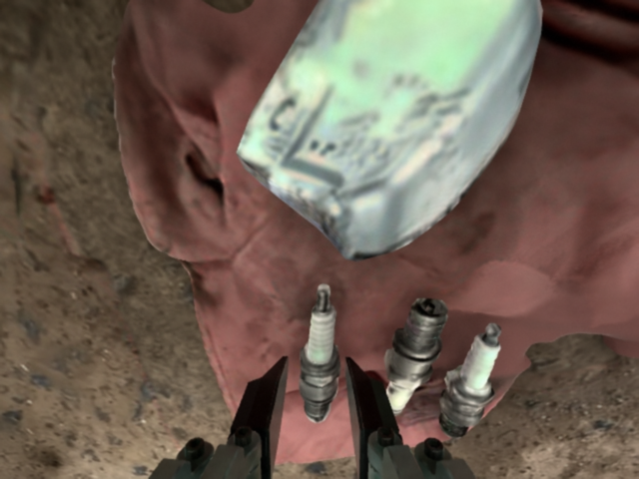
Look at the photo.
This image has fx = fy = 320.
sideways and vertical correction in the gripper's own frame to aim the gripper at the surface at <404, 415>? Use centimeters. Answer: The gripper should go 5.0 centimeters to the right and 4.0 centimeters down.
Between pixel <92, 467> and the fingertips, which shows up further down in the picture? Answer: Pixel <92, 467> is further down in the picture.
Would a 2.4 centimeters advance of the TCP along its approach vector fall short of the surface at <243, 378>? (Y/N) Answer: N
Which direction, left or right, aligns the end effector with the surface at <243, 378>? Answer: Left, as far as I can tell.
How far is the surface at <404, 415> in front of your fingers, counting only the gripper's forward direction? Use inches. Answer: About 0.5 inches, forward only.
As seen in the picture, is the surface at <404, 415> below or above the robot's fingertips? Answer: In the picture, the surface at <404, 415> is below the robot's fingertips.
